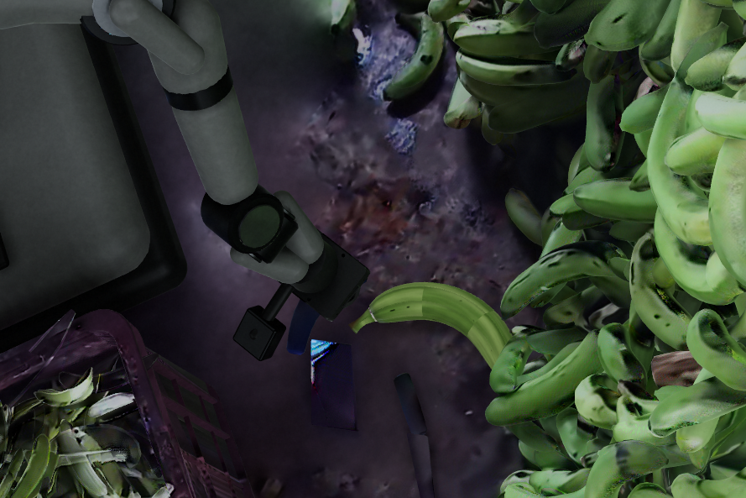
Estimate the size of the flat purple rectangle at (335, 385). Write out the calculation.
True size ≈ 9.4 cm
Opposite edges: (335, 341), (335, 428)
Size in the image = 428 - 341 = 87 px
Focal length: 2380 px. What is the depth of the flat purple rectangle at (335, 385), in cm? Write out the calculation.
Distance = focal length · true size / size in the image = 2380 · 9.4 / 87 = 257.1 cm
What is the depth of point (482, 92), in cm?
241.1
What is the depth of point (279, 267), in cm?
236.6
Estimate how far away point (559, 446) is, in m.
2.400
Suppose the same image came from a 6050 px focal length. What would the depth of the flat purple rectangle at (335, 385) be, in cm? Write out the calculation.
Distance = focal length · true size / size in the image = 6050 · 9.4 / 87 = 653.7 cm
